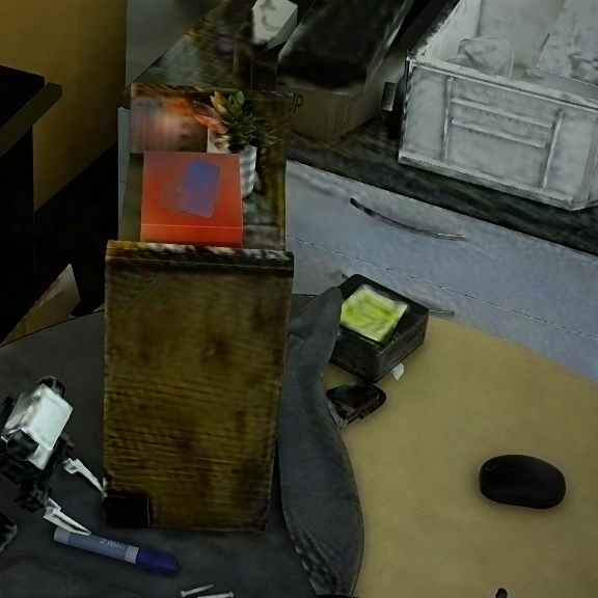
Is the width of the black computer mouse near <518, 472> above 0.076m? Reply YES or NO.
NO
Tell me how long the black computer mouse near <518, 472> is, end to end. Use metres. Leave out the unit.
0.09
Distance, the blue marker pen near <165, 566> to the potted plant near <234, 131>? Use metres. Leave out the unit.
0.45
